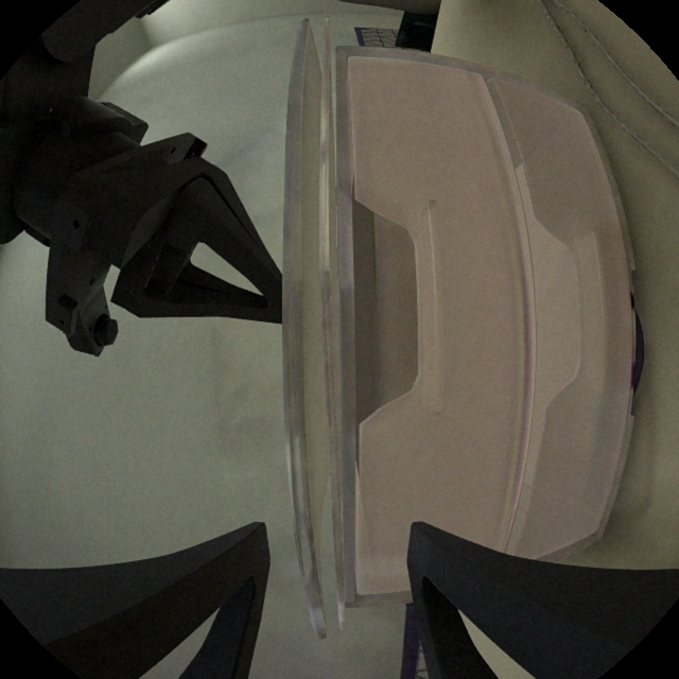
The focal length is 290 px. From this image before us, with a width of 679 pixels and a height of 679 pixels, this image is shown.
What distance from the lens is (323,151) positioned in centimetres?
6.8

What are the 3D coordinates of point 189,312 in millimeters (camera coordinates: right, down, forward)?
(-70, -13, 124)

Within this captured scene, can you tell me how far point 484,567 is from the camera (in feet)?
0.093

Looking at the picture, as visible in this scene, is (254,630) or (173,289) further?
(173,289)

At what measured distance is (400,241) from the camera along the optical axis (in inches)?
3.36

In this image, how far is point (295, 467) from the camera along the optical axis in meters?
0.063

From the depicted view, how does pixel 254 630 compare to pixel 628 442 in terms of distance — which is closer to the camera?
pixel 254 630

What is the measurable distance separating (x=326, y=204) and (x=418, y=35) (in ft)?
4.660

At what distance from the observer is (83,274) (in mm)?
83

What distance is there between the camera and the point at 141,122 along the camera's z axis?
0.303 ft

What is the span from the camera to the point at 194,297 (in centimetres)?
12.4

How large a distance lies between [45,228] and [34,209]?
1.0 cm

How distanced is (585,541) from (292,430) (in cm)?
15.4

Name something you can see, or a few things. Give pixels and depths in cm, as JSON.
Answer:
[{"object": "pinkish white drawer box", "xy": [505, 245], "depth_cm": 8.0}]

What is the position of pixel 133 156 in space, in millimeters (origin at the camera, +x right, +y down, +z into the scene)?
(-71, -63, 70)

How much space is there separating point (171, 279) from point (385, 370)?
97 millimetres

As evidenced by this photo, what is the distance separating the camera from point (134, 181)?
0.064 metres
